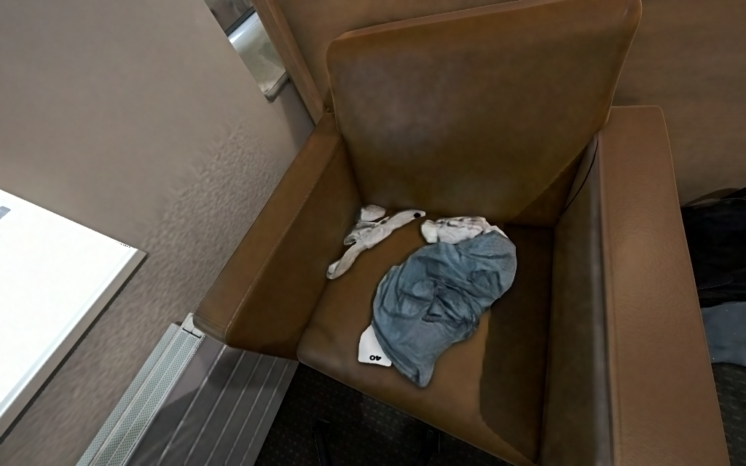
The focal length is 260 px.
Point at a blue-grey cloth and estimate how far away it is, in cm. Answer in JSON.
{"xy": [446, 313], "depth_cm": 60.6}
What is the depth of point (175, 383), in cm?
55.6
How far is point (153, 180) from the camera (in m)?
0.572
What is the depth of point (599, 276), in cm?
37.6
